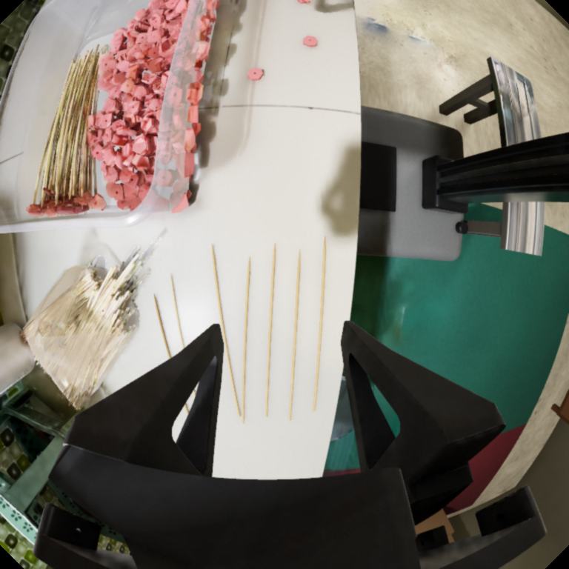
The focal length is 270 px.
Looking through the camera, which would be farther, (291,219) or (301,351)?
(301,351)

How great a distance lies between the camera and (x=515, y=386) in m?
1.16

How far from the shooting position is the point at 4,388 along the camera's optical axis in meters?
0.19

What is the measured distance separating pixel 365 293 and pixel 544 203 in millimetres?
756

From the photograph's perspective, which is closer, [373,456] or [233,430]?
[373,456]

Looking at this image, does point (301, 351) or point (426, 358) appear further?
point (426, 358)

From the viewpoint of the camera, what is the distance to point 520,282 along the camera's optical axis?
1000 mm

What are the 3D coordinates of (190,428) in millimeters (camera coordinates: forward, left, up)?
(87, 36, -55)

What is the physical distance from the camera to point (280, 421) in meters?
0.28

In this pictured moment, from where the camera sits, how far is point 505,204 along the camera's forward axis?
1.810 ft

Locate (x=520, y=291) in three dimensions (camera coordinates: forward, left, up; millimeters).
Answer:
(1011, -1242, -37)

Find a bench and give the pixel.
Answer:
[516, 98]

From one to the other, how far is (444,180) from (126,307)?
0.74 metres

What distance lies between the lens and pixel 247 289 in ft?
0.80

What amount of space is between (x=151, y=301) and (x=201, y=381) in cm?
18.0

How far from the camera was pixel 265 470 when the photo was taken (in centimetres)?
30.4

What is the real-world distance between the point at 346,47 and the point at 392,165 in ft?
1.82

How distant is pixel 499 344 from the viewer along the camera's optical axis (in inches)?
42.27
